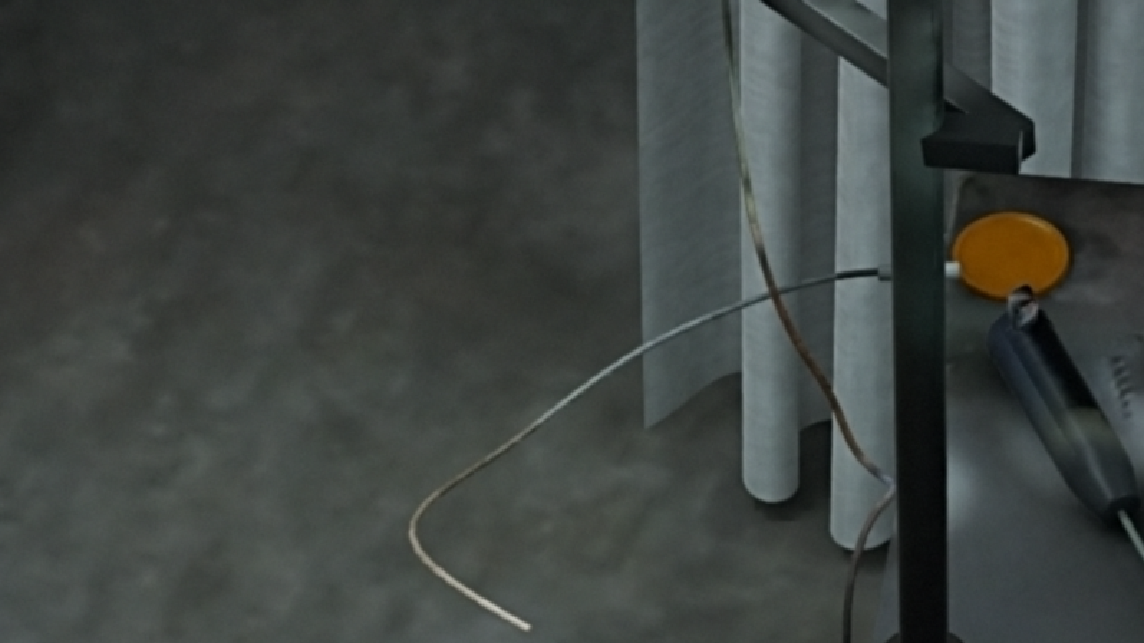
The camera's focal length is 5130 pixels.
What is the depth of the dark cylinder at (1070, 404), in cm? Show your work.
True size ≈ 3.9 cm
Opposite edges: (1032, 427), (1092, 392)
Size in pixels = sqrt((1092 - 1032)^2 + (427 - 392)^2) = 69 px
Depth = focal length * true size / size in pixels = 5130 * 3.9 / 69 = 290.0 cm
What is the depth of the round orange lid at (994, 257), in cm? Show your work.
True size ≈ 6.8 cm
Opposite edges: (952, 257), (1069, 257)
Size in pixels = 1069 - 952 = 117 px
Depth = focal length * true size / size in pixels = 5130 * 6.8 / 117 = 298.2 cm
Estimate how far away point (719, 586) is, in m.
3.948
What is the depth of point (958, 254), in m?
2.995
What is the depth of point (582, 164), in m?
4.227
